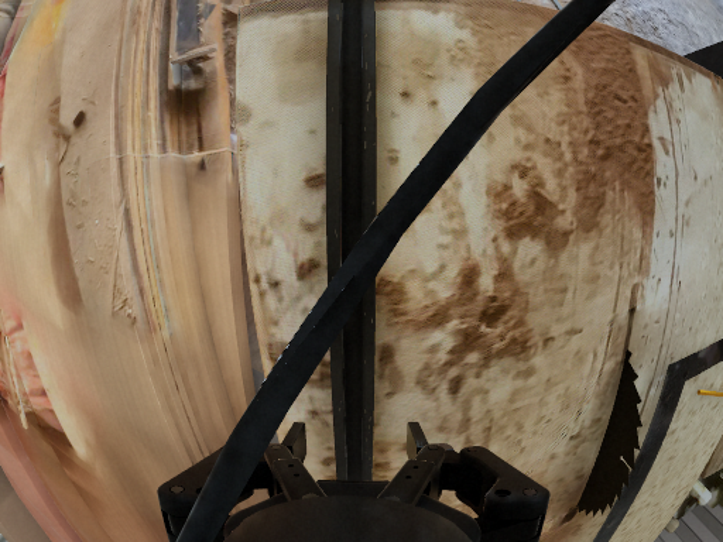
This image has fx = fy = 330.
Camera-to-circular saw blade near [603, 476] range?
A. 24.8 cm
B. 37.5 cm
A
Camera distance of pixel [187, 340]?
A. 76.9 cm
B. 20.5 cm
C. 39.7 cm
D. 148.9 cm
A
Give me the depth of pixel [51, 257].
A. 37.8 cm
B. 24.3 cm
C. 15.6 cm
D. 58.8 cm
D
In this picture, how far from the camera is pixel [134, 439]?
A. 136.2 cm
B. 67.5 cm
B
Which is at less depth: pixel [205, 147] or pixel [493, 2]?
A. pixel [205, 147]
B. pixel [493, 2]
B
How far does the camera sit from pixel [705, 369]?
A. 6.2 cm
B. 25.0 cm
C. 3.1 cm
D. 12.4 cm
B
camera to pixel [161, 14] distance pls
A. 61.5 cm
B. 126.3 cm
A
